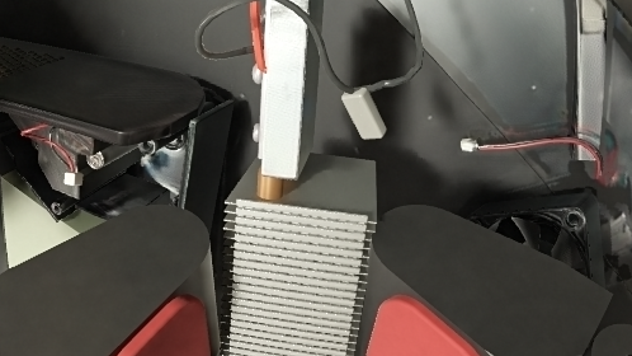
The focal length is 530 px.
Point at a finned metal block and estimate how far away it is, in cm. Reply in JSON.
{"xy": [281, 202], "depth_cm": 11.7}
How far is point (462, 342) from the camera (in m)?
0.09
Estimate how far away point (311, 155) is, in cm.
15.2
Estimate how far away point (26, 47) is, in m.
0.22
